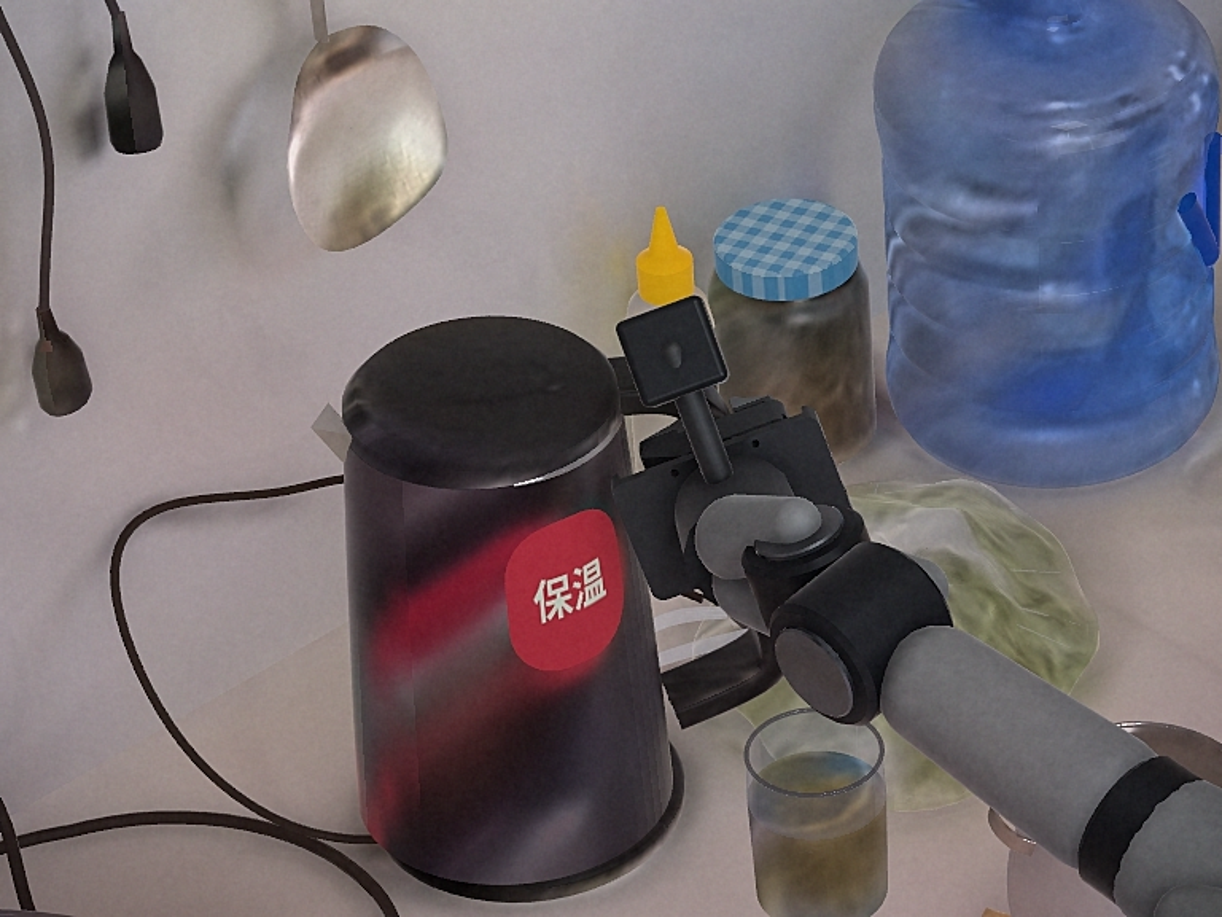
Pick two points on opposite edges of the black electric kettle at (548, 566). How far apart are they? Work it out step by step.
Real size ~ 27.1 cm
Edge pixels: (517, 316), (587, 868)
Size in the image = sqrt((587 - 517)**2 + (868 - 316)**2) = 556 px
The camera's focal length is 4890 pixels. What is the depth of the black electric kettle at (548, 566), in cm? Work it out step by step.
Distance from the camera = focal length * real size / size in the image = 4890 * 27.1 / 556 = 238.3 cm
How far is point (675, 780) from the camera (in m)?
2.45
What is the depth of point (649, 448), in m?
2.29
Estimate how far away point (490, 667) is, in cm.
230.9
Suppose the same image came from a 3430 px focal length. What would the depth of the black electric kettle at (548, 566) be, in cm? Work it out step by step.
Distance from the camera = focal length * real size / size in the image = 3430 * 27.1 / 556 = 167.2 cm
